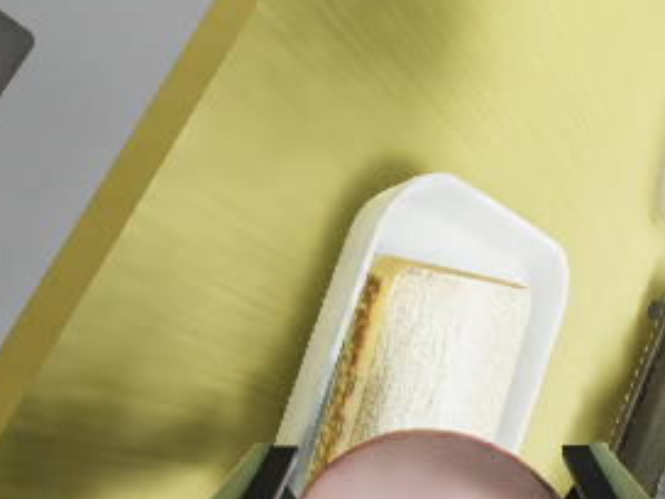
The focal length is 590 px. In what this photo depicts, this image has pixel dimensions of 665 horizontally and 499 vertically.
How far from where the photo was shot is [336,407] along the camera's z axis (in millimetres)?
207

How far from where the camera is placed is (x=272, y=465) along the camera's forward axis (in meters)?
0.159

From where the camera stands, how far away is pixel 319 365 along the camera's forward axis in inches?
7.48

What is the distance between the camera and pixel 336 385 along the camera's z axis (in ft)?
0.686

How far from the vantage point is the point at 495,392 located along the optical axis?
0.266 meters

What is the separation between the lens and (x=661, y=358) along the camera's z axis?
0.393 meters

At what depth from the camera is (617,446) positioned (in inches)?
15.31

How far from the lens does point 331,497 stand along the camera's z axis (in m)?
0.166
